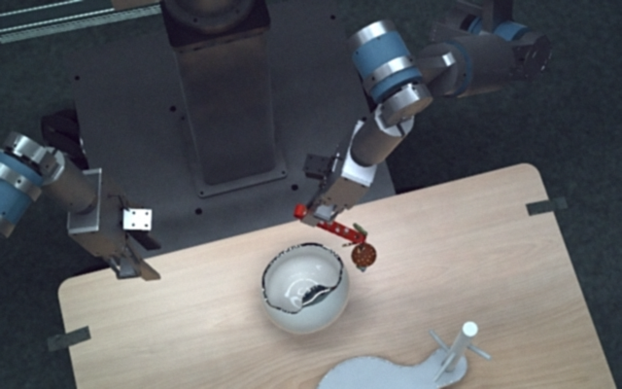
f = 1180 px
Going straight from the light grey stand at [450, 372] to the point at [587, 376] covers 0.21 meters.
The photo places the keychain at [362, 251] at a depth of 1.71 meters.
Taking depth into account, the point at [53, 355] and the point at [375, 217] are 0.91 meters apart.
